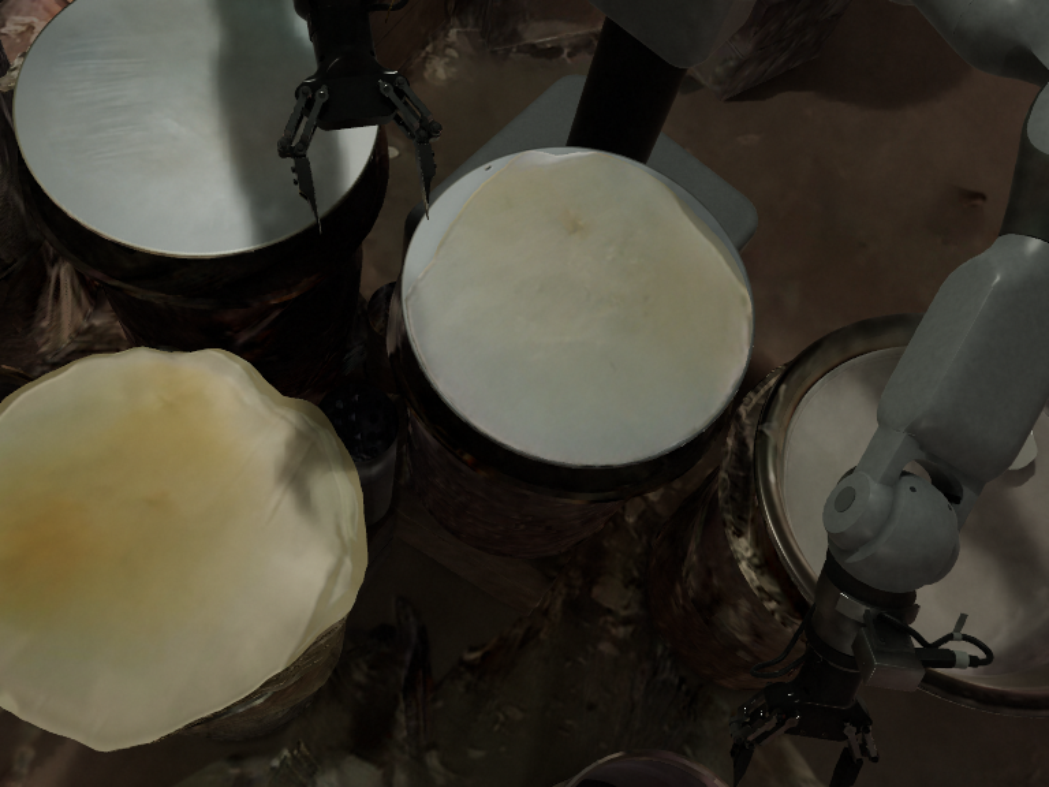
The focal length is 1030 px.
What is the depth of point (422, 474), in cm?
143.4
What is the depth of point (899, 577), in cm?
77.6
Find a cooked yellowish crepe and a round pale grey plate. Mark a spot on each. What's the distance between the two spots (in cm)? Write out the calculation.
Cooked yellowish crepe: pixel (557, 325), depth ≈ 112.3 cm
Round pale grey plate: pixel (415, 257), depth ≈ 113.3 cm
Difference in the image plane ≈ 17.4 cm
Depth difference = 113.3 - 112.3 = 1.0 cm
Total distance = √(difference in the image plane² + depth difference²) = √(17.4² + 1.0²) = 17.4 cm
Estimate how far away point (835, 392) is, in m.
1.35
